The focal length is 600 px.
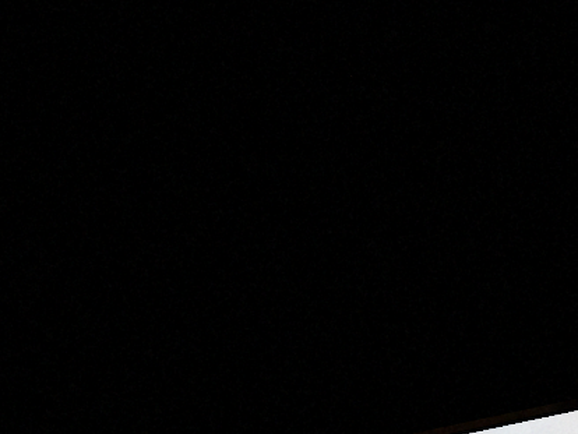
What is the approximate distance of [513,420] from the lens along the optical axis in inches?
98.41

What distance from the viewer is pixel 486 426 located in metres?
2.501

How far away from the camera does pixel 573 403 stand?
250.2 centimetres

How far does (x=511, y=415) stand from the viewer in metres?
2.511

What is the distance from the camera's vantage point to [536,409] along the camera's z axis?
8.236 feet
